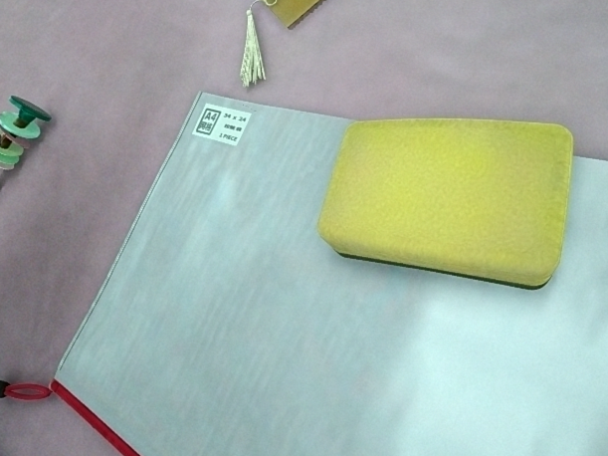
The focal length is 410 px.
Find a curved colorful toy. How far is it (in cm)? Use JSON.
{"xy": [7, 157], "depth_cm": 41.3}
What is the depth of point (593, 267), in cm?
18.1
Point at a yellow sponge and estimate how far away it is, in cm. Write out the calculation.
Location: (408, 193)
Edges: (332, 171), (567, 211)
Span in pixels = sqrt((567 - 332)^2 + (211 - 171)^2) = 238 px
Real span: about 10.8 cm
Depth = focal length * real span / span in pixels = 410 * 10.8 / 238 = 18.6 cm
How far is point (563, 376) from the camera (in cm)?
17.4
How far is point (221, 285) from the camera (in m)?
0.27
